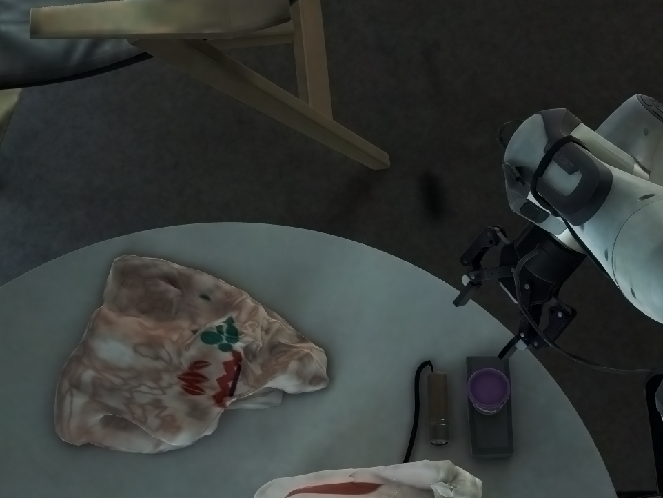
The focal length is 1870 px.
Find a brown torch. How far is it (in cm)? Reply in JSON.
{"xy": [436, 406], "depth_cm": 227.9}
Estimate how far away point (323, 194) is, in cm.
321.5
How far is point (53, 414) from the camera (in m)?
2.30
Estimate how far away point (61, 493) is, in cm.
226.3
